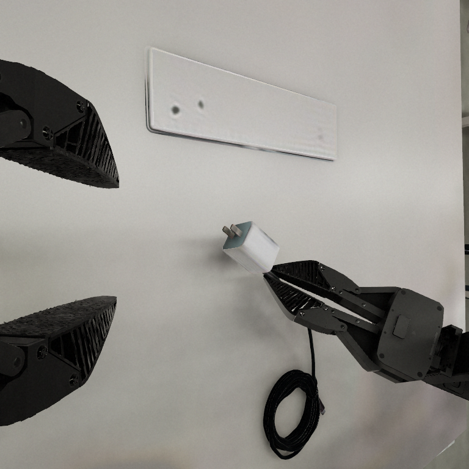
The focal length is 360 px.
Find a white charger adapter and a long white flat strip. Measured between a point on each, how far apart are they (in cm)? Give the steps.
White charger adapter: pixel (252, 239), depth ≈ 36.6 cm
Long white flat strip: pixel (222, 111), depth ≈ 41.6 cm
Offset in the image plane ≈ 15.0 cm
Depth offset = 41.6 − 36.6 = 5.0 cm
Distance = √(offset in the image plane² + depth offset²) = √(15.0² + 5.0²) = 15.8 cm
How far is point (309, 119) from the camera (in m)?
0.50
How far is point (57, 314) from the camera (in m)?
0.15
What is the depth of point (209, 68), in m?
0.41
